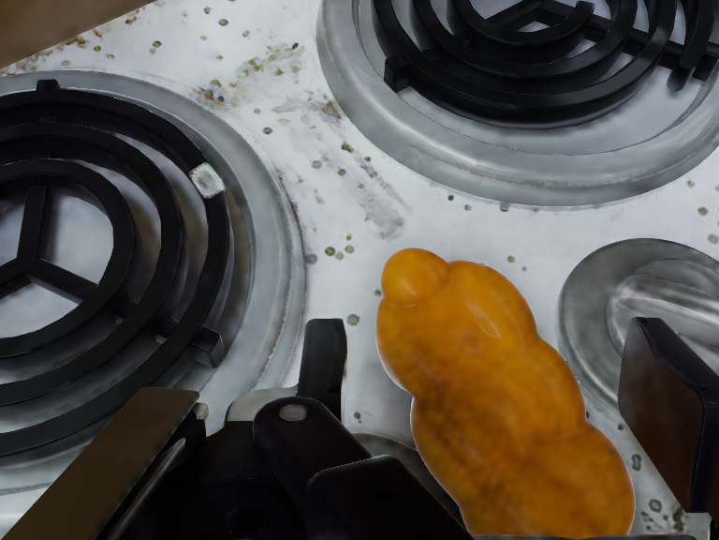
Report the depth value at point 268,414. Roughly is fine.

About 12 centimeters

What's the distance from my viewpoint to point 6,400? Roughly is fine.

About 17 centimeters

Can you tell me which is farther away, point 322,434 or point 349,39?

Point 349,39

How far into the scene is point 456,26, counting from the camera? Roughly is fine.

About 24 centimeters

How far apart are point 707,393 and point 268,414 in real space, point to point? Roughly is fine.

About 7 centimeters

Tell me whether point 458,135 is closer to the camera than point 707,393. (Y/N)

N

